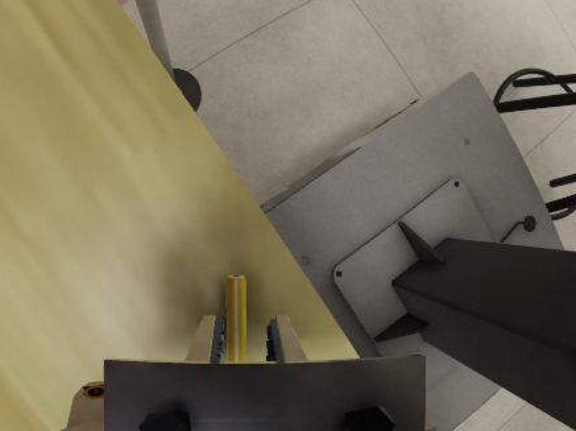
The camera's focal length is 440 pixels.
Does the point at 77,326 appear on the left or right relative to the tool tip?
Left.

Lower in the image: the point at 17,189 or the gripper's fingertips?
The gripper's fingertips.

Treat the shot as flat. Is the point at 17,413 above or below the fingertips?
Below.

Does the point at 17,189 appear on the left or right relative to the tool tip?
Left.

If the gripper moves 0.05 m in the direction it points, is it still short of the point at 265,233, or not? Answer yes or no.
No.

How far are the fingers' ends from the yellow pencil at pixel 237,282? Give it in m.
0.025 m.

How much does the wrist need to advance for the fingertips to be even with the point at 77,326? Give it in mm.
16 mm.

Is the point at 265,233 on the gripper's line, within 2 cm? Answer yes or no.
No.

